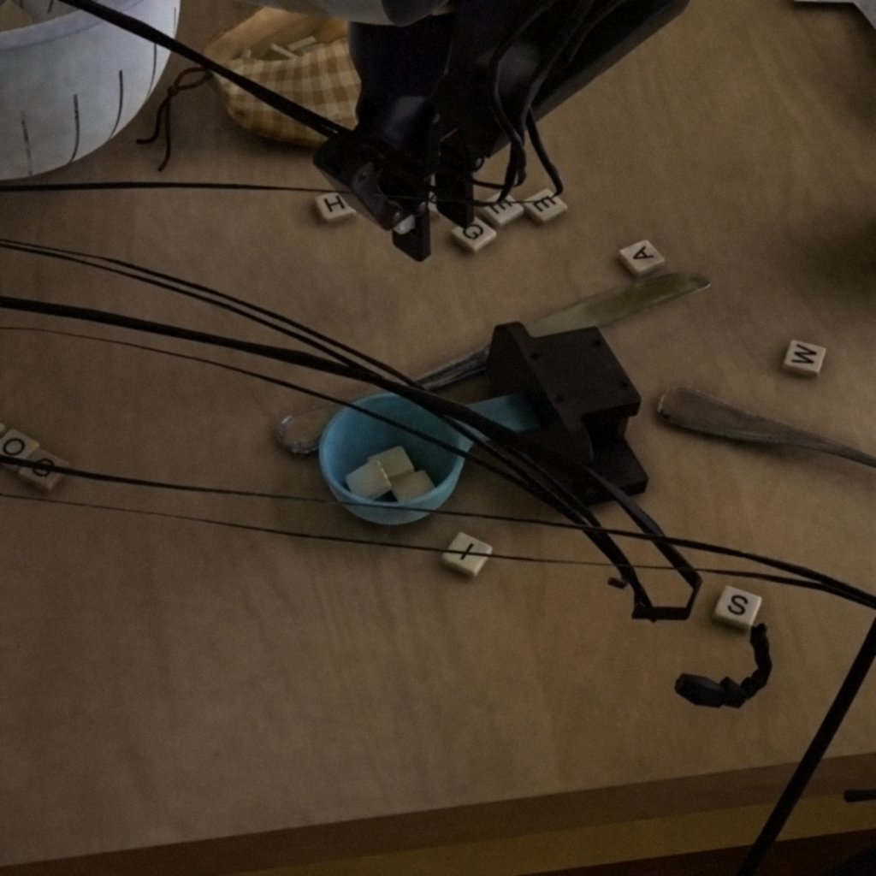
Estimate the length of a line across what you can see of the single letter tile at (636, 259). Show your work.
Actual span ~ 1.9 cm
Edges: (625, 265), (656, 251)
Span in pixels = sqrt((656 - 625)**2 + (265 - 251)**2) = 34 px
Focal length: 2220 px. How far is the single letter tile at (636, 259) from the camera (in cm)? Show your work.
Distance = focal length * actual span / span in pixels = 2220 * 1.9 / 34 = 124.1 cm
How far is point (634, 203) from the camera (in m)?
1.234
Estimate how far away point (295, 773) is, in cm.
100.0
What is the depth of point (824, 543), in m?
1.084
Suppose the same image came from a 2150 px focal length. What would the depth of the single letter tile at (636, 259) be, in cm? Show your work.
Distance = focal length * actual span / span in pixels = 2150 * 1.9 / 34 = 120.1 cm
